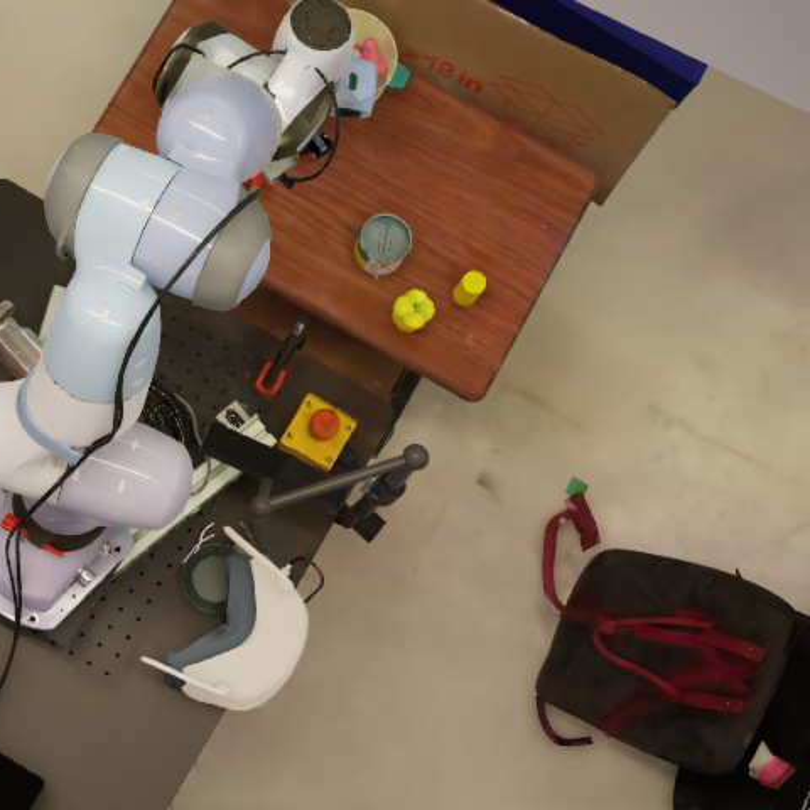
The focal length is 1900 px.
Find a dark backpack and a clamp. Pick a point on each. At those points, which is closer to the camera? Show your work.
Dark backpack: pixel (664, 653), depth ≈ 292.2 cm
Clamp: pixel (275, 377), depth ≈ 241.4 cm
Compare the depths: 241.4 < 292.2
Closer: clamp
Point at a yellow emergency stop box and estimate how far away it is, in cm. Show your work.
Pixel: (323, 429)
Edge pixels: (292, 420), (357, 456)
Apparent size = sqrt((357 - 292)^2 + (456 - 420)^2) = 74 px
True size ≈ 9.7 cm
Depth = focal length * true size / apparent size = 1900 * 9.7 / 74 = 249.1 cm
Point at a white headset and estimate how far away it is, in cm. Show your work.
Pixel: (220, 579)
Edge pixels: (197, 699), (268, 558)
Apparent size = sqrt((268 - 197)^2 + (699 - 558)^2) = 158 px
True size ≈ 19.5 cm
Depth = focal length * true size / apparent size = 1900 * 19.5 / 158 = 234.5 cm
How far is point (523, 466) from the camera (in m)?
3.17
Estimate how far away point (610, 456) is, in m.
3.18
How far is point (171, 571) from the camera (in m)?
2.37
